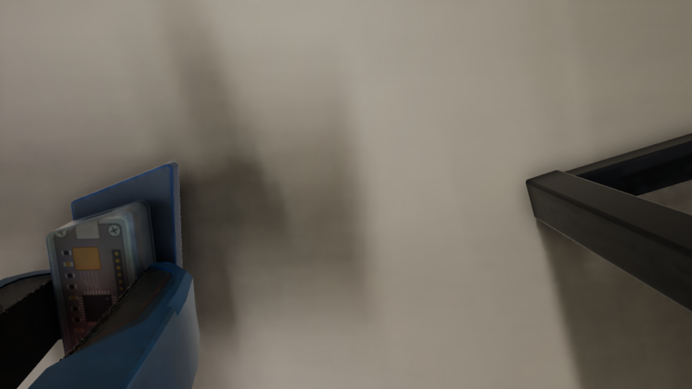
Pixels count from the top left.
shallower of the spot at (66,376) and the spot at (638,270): the spot at (66,376)
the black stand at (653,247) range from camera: 128 millimeters
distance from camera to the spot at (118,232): 165 millimeters
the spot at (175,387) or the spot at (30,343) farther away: the spot at (30,343)
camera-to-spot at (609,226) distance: 148 millimeters
